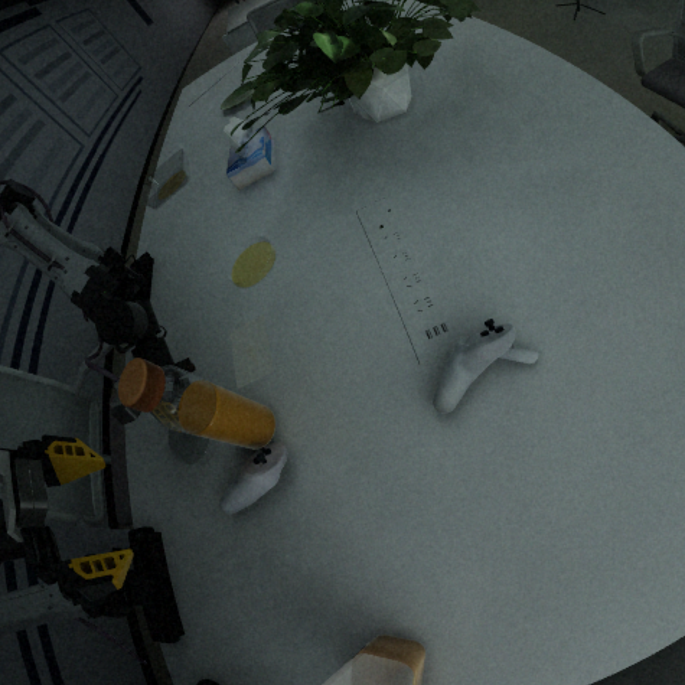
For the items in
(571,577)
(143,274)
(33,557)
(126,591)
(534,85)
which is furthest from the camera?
(143,274)

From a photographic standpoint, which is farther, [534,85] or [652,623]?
[534,85]

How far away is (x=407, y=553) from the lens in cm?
35.4

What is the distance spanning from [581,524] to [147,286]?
2.935ft

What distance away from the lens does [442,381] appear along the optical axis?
387 mm

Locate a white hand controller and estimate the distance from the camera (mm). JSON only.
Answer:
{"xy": [491, 346], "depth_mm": 350}

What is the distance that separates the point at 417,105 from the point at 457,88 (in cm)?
10.6

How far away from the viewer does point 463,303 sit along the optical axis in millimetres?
443

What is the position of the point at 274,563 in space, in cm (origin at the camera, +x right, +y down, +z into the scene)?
(-9.4, 28.6, 40.8)

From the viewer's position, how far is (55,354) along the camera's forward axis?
1.604 meters

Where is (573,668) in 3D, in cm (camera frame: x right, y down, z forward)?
(24.4, 35.5, 21.9)

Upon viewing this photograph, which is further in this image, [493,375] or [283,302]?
[283,302]

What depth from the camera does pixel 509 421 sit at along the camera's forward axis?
1.201 feet

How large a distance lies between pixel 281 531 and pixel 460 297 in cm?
38.2

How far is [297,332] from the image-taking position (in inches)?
20.82

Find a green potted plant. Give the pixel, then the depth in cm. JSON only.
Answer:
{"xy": [374, 81], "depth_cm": 57.1}

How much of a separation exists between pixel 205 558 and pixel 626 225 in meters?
0.785

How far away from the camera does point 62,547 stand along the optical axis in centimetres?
115.2

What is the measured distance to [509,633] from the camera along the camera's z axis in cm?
27.0
